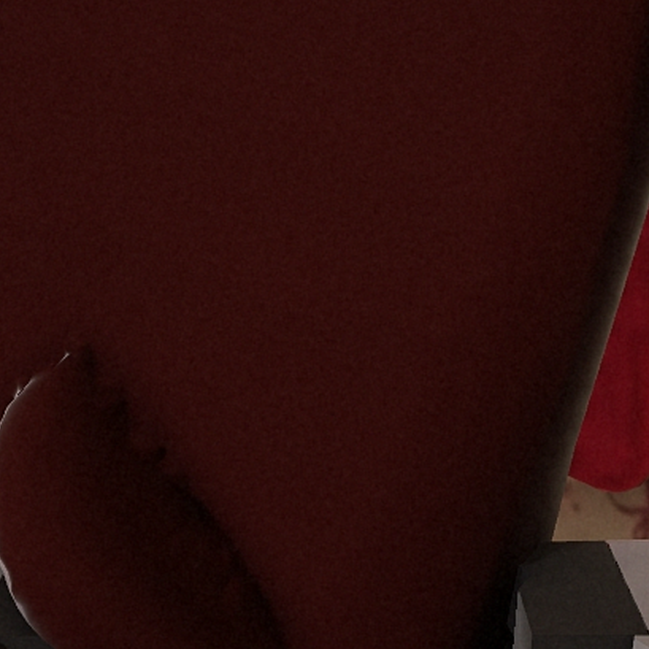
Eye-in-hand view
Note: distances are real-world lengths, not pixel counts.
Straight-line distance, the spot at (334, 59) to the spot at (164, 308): 0.026 m.
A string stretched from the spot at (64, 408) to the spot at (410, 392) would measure 0.029 m.
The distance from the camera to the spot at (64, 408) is 0.089 m.
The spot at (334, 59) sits 0.080 m from the camera.
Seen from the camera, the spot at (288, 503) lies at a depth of 0.089 m.
